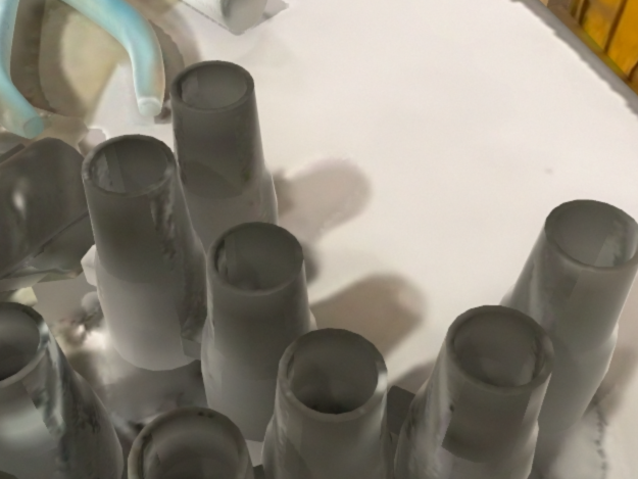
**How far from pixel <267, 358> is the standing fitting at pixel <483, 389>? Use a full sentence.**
The straight-line distance between the standing fitting at pixel <483, 389> and pixel <267, 358> is 4.1 cm.

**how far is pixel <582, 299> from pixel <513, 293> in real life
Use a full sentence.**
Pixel <582, 299> lies at a distance from pixel <513, 293> of about 1.7 cm.

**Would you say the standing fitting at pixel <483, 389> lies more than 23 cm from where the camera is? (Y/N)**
N

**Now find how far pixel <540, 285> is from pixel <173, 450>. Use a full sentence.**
The distance from pixel <173, 450> to pixel <540, 285> is 6.8 cm.

